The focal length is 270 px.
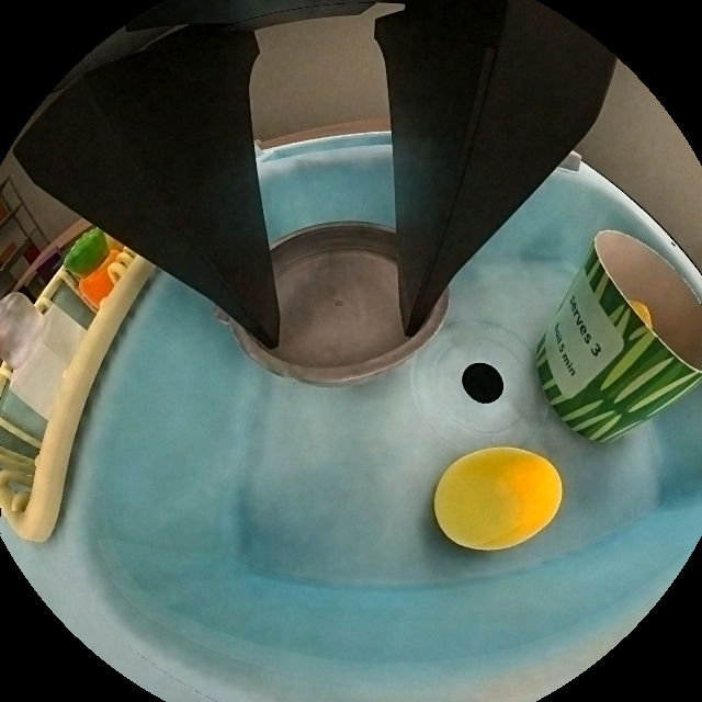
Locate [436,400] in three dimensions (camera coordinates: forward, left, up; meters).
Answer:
(0.097, -0.031, -0.018)

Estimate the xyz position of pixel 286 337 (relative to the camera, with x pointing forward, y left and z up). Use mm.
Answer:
(80, 19, 4)

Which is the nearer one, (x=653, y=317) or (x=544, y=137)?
(x=544, y=137)

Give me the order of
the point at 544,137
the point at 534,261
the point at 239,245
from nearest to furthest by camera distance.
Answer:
the point at 544,137
the point at 239,245
the point at 534,261

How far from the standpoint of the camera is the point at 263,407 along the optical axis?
0.334 ft

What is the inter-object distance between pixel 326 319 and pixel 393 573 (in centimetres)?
8.2

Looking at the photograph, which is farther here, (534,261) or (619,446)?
(534,261)

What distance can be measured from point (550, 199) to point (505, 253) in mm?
46

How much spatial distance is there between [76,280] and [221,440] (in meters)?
0.165

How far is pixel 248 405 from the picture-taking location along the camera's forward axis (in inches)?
3.93

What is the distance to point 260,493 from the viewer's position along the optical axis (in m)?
0.083

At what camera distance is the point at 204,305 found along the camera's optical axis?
0.287ft

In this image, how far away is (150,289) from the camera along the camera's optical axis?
0.069 metres

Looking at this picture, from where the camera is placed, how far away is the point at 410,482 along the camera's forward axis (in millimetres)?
80

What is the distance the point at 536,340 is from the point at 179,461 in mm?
144

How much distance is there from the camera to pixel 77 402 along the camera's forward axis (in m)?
0.042

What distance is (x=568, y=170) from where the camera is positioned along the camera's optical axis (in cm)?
9.9
